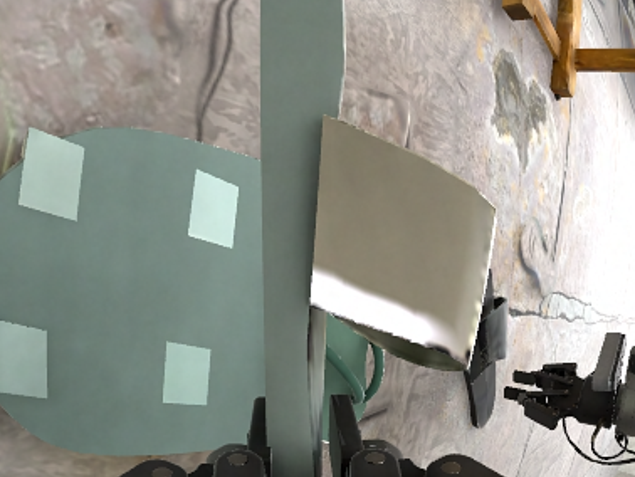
Which is at a greater distance from the camera, the grey sandal located at (x=341, y=195) or the surface at (x=0, y=398)? Answer: the surface at (x=0, y=398)
Find the distance between the surface at (x=239, y=434) and the camera. Answer in inches. Answer: 15.4 in
Give an estimate of the distance between the surface at (x=104, y=96) and the grey sandal located at (x=341, y=195). Answer in inches. Answer: 11.1 in
What's the z-distance of the surface at (x=278, y=71) from the camera, in inches? Answer: 5.4 in
quick check: the surface at (x=104, y=96) or the surface at (x=311, y=333) closer to cam? Answer: the surface at (x=311, y=333)
Which is farther out, the surface at (x=288, y=350) or the surface at (x=103, y=199)? Answer: the surface at (x=103, y=199)
Straight-line distance, the surface at (x=0, y=398) to the surface at (x=278, y=71), in inches? Answer: 10.8 in
Kindly provide the distance between the surface at (x=311, y=333) and the surface at (x=239, y=434). Answer in inches. Answer: 12.1 in
